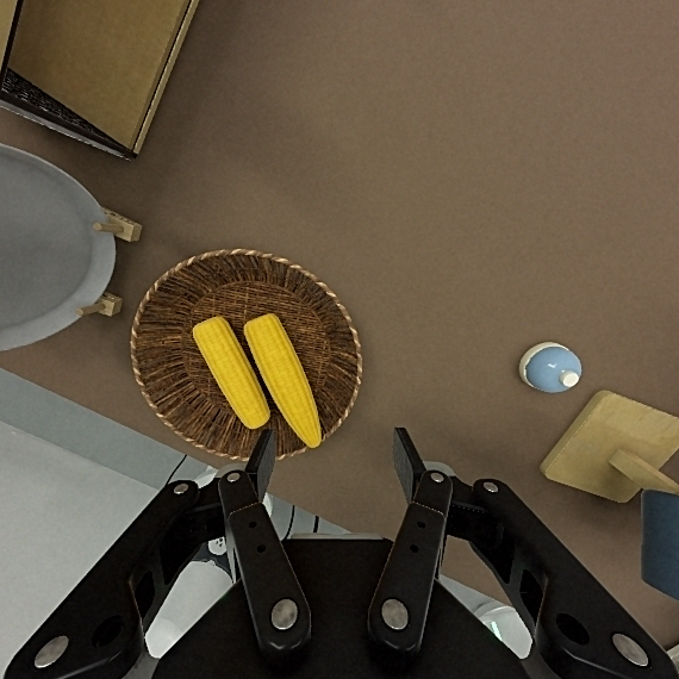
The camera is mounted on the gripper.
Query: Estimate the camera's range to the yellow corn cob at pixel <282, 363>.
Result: 320 millimeters.
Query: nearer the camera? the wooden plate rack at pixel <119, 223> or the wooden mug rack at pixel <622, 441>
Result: The wooden plate rack.
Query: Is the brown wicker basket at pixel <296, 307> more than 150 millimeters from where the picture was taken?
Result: Yes.
